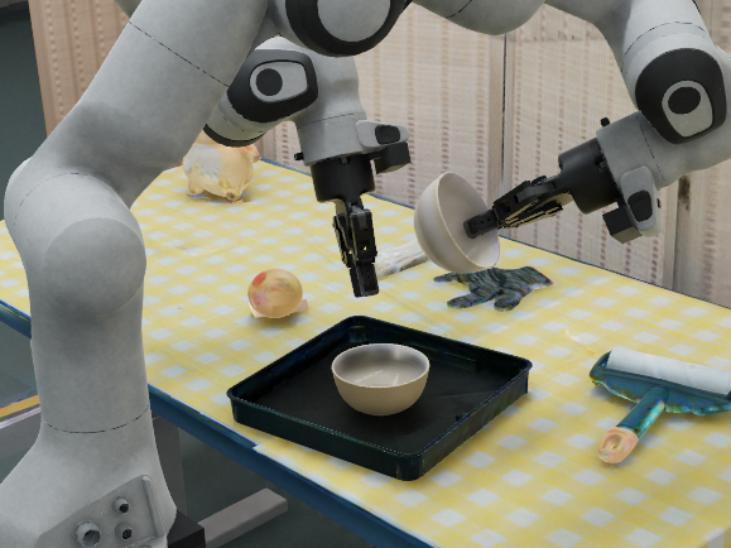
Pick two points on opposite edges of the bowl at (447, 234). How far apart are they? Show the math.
Real size ≈ 10.9 cm
Edge pixels: (434, 180), (472, 272)
Size in pixels = √((472 - 434)² + (272 - 180)²) = 100 px
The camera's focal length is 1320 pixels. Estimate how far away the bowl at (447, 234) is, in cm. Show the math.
Depth = focal length × real size / size in pixels = 1320 × 10.9 / 100 = 143.9 cm
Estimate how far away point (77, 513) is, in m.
1.300
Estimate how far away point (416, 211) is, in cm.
145.9
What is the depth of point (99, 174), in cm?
126.0
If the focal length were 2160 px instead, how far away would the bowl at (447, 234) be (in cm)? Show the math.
Depth = focal length × real size / size in pixels = 2160 × 10.9 / 100 = 235.4 cm
